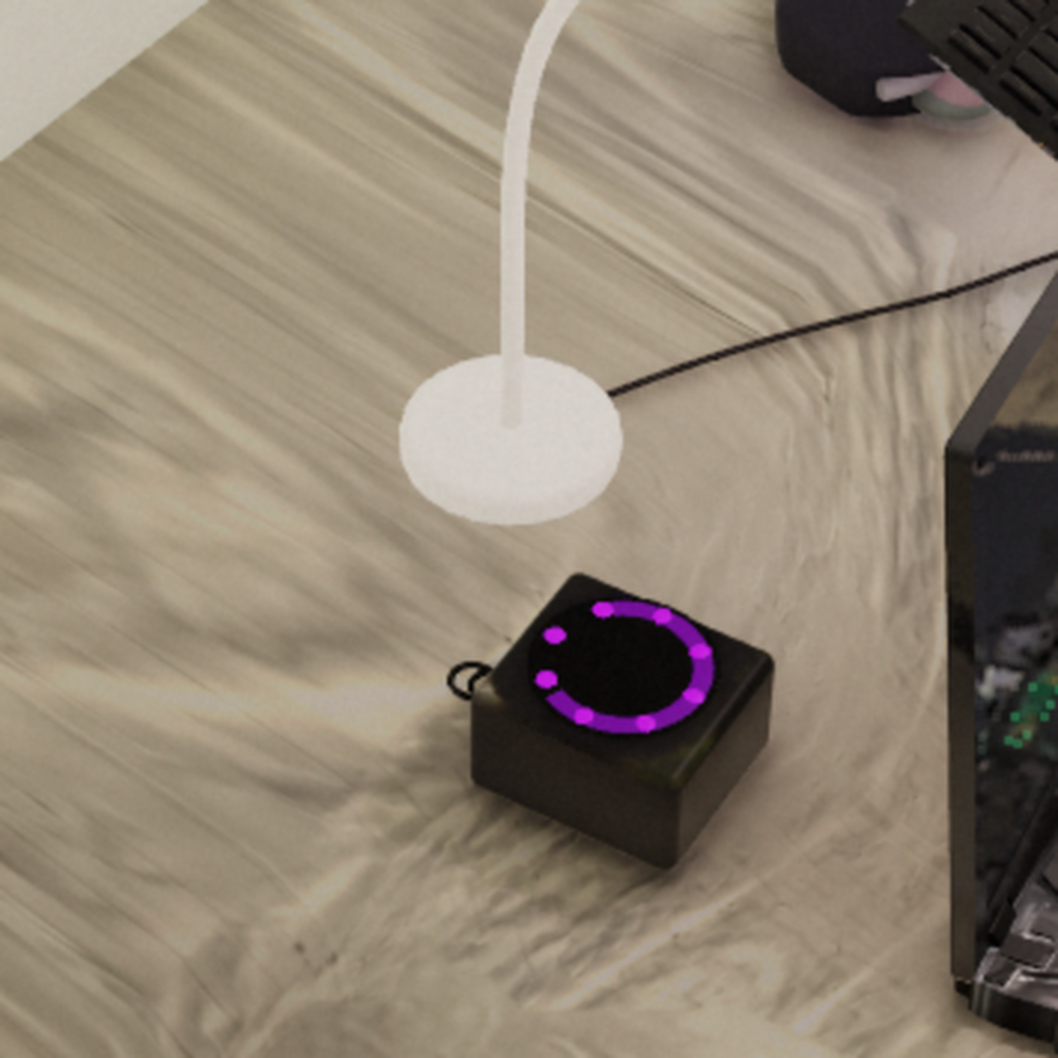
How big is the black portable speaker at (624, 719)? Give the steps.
Actual size ≈ 10.9 cm
Opposite edges: (498, 661), (743, 774)
Size in the image = √((743 − 498)² + (774 − 661)²) = 270 px
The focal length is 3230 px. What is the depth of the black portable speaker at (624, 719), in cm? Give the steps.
Depth = focal length × actual size ÷ size in the image = 3230 × 10.9 ÷ 270 = 130.4 cm
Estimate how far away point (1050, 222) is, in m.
1.589
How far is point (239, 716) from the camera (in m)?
1.336
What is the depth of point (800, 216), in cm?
158.9
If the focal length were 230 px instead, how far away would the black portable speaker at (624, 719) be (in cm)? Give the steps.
Depth = focal length × actual size ÷ size in the image = 230 × 10.9 ÷ 270 = 9.3 cm
